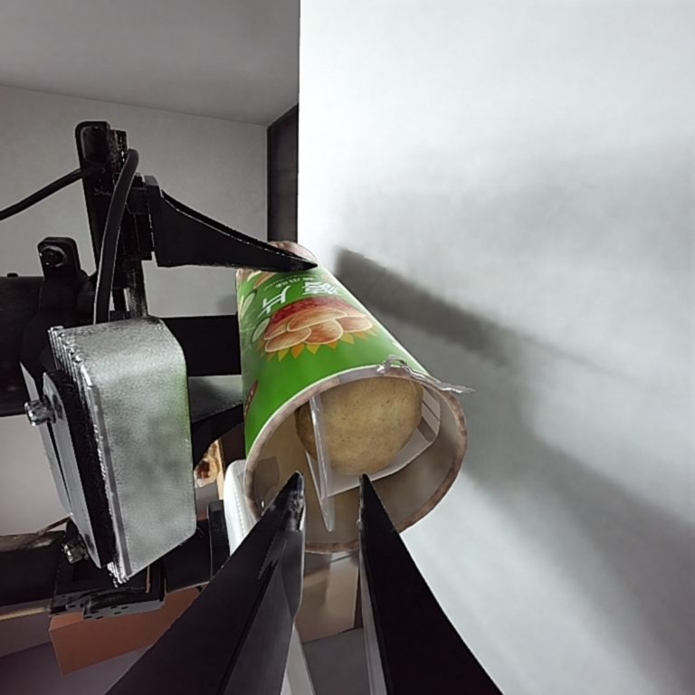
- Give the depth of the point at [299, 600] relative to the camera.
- 3.4 inches.
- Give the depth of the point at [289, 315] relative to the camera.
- 5.5 inches.
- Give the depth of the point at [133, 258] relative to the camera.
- 5.9 inches.
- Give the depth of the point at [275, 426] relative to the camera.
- 3.7 inches.
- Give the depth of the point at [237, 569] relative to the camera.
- 2.9 inches.
